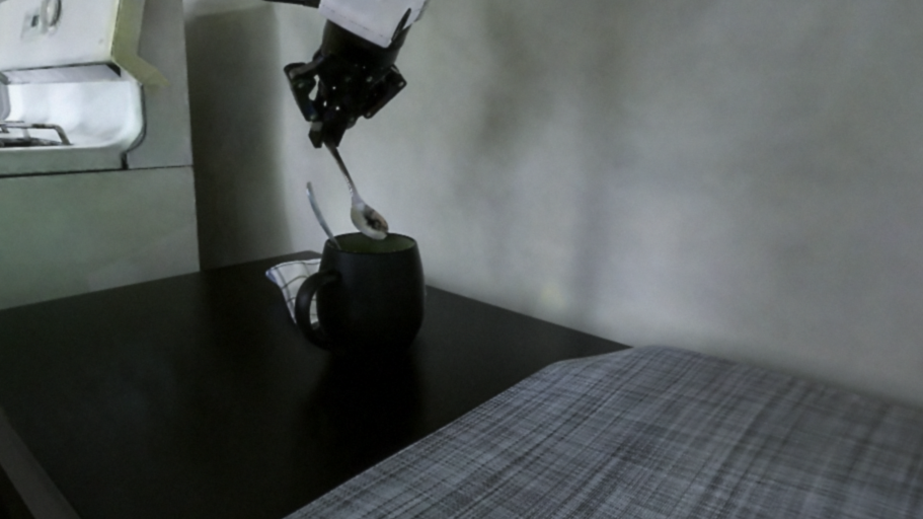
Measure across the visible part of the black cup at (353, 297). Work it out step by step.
Physical size ≈ 12.2 cm
Endpoints: (296, 297), (425, 297)
Apparent size = 425 - 296 = 129 px
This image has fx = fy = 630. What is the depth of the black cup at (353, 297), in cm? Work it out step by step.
Depth = focal length * physical size / apparent size = 630 * 12.2 / 129 = 59.6 cm
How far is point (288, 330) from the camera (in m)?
0.670
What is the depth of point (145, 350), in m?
0.615
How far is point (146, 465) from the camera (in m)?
0.423
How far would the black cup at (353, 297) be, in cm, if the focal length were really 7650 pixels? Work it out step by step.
Depth = focal length * physical size / apparent size = 7650 * 12.2 / 129 = 723.5 cm
